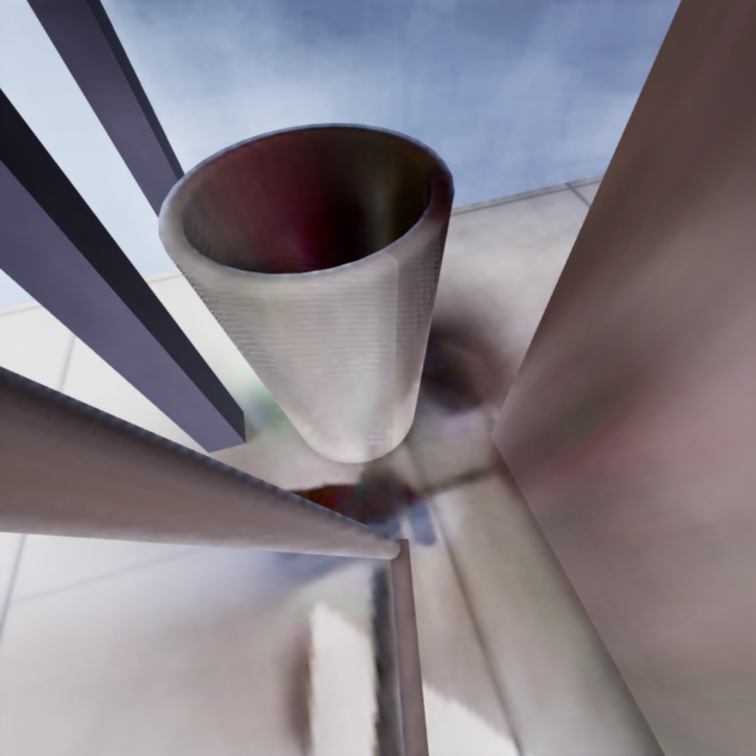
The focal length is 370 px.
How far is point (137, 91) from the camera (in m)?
0.348
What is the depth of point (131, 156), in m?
0.374
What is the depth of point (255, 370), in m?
0.260
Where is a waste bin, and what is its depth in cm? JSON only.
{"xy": [279, 238], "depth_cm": 30.1}
